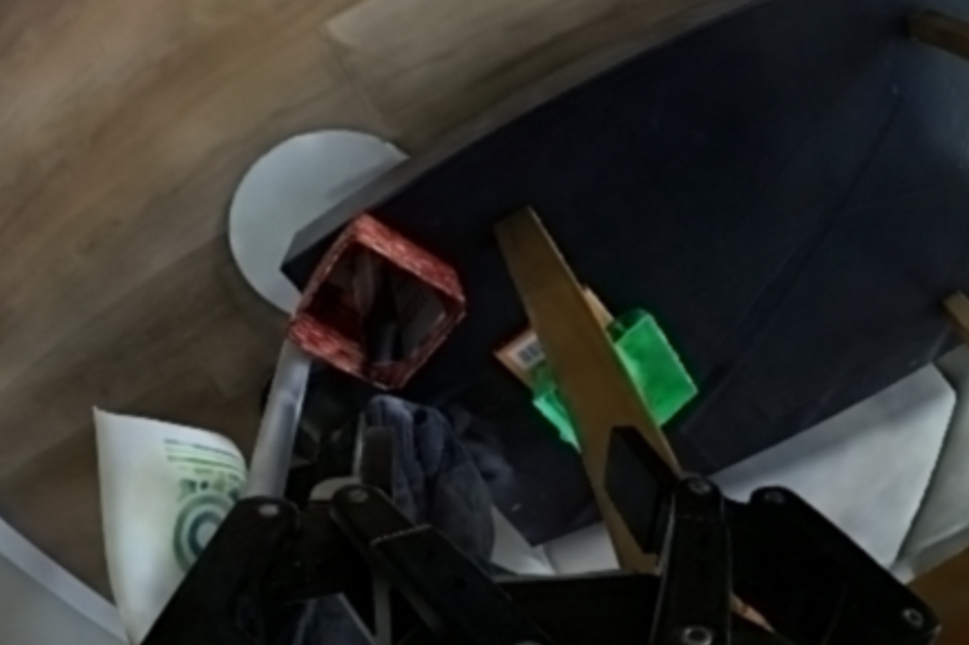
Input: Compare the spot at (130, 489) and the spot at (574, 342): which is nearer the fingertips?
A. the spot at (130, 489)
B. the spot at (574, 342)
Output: B
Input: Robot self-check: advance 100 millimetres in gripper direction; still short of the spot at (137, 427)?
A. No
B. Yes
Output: B
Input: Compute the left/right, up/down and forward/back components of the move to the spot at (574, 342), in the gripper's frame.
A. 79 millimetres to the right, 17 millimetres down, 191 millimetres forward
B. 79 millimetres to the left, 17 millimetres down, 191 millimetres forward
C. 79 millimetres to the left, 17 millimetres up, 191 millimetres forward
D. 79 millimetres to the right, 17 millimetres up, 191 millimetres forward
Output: A
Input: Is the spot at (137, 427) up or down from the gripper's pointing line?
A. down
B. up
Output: A
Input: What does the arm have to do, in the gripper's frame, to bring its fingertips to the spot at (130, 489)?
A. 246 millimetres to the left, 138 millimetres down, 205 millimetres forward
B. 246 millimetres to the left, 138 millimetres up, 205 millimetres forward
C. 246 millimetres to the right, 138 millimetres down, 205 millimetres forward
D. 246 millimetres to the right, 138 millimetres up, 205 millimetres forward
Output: A
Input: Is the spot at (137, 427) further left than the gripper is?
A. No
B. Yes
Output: B
